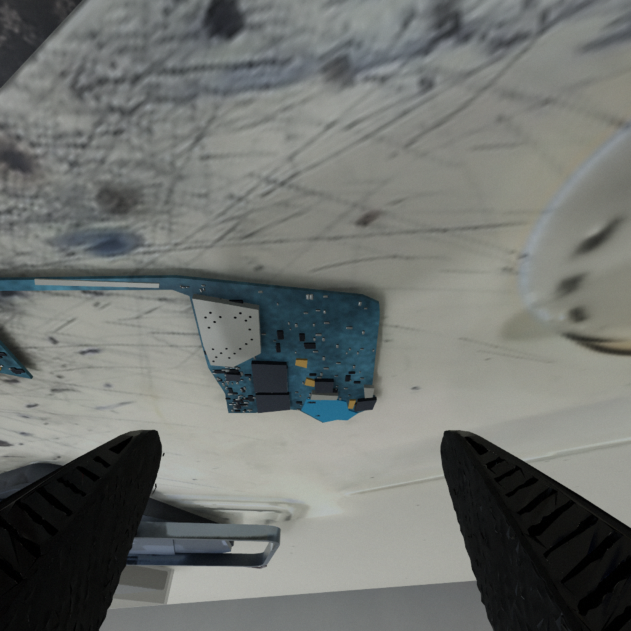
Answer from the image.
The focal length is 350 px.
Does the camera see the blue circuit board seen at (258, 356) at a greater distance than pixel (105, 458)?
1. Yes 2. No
1. Yes
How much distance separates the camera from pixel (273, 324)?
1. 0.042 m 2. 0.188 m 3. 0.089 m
3. 0.089 m
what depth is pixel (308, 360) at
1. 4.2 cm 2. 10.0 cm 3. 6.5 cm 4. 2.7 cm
2. 10.0 cm
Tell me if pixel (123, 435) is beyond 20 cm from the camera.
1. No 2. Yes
1. No
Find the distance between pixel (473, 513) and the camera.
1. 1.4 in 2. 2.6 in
2. 2.6 in
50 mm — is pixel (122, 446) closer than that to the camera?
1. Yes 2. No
2. No
